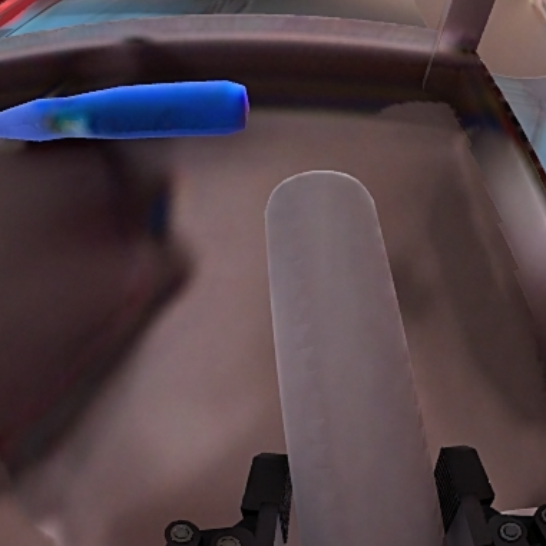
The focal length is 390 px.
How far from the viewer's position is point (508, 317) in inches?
6.11

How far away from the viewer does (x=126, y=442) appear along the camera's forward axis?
0.14 metres

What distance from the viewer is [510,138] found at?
0.16 meters

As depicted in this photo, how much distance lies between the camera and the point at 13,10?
0.99 metres

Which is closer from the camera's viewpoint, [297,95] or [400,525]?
[400,525]

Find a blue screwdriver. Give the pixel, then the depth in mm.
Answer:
(53,118), 190 mm

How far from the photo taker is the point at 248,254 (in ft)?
0.57

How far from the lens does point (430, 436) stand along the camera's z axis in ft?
0.44

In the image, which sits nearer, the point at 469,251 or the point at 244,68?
the point at 469,251

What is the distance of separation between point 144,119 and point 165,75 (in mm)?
74

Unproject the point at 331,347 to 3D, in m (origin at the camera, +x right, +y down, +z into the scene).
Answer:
(0.013, 0.017, 0.084)

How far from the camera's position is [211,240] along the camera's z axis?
0.18m

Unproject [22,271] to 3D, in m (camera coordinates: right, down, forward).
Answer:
(-0.128, 0.005, 0.169)

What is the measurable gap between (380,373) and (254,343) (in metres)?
0.08

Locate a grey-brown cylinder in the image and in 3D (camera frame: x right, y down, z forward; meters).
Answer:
[320, 344], at (0.010, 0.016, 0.085)

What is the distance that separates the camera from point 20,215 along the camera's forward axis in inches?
7.25

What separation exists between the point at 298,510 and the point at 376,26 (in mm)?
248

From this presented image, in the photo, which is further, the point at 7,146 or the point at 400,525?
the point at 7,146

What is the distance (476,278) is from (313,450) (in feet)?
0.42
